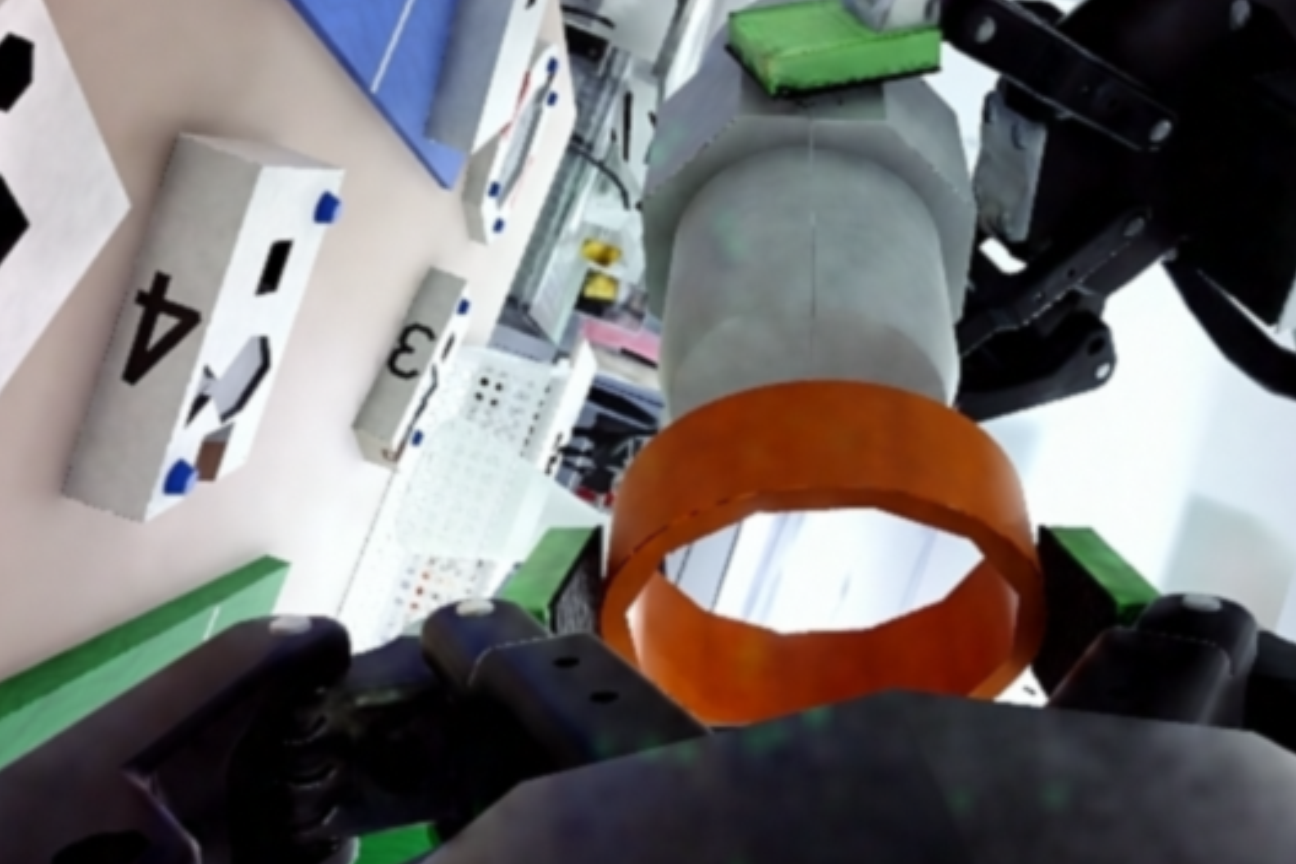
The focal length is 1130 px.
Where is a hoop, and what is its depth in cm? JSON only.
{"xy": [649, 622], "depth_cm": 17.8}
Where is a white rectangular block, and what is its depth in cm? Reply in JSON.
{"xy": [182, 430], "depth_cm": 30.0}
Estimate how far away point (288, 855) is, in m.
0.117
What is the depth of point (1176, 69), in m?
0.249
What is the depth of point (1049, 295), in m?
0.267
